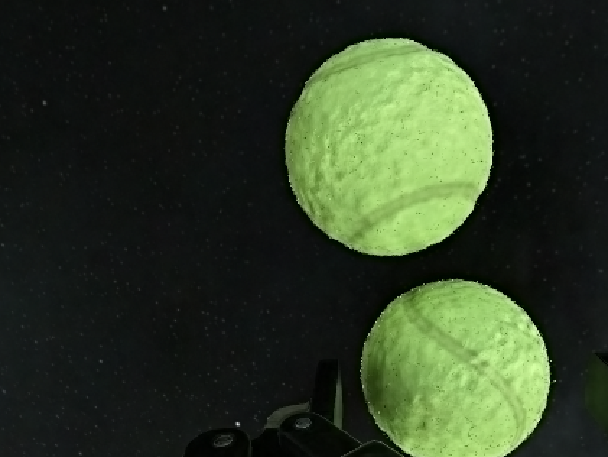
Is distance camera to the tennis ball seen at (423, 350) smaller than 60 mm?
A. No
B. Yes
A
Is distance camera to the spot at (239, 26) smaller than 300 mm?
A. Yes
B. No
A
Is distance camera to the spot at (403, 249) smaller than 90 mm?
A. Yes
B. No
B
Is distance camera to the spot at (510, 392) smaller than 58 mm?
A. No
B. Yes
A
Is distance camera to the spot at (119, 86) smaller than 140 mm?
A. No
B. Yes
A
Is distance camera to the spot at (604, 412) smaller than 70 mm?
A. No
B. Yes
A
